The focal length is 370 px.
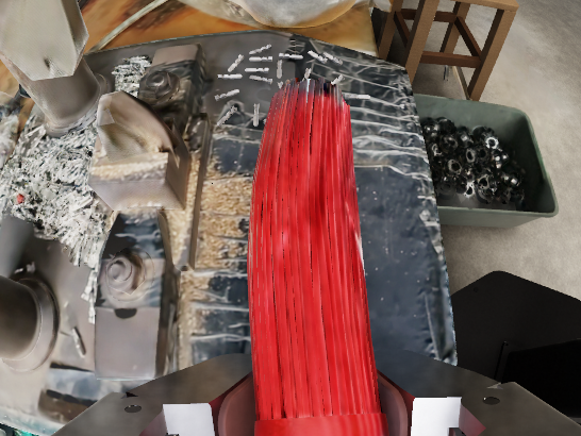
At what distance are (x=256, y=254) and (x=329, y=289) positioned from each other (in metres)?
0.029

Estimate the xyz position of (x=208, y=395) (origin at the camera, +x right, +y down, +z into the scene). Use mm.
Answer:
(-26, 54, 104)

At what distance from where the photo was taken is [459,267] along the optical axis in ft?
3.590

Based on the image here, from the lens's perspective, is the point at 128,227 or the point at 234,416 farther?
the point at 128,227

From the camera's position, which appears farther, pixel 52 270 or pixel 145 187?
pixel 52 270

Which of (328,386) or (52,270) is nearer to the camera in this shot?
(328,386)

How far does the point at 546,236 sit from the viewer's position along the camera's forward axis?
1.117m

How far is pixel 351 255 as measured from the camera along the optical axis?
131mm

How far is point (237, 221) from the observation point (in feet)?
0.660

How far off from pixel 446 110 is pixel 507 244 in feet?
1.644

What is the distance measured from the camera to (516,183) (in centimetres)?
108.2

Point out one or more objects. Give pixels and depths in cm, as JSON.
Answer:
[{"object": "crimping die", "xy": [170, 132], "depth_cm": 16.5}]

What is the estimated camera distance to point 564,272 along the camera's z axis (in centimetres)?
106.0

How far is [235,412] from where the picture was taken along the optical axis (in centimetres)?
10.6

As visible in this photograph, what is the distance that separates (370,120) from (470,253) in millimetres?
1049

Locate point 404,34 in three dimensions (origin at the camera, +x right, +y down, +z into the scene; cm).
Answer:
(37.8, -62.7, 112.6)

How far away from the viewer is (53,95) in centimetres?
20.7

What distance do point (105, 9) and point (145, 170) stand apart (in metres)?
0.387
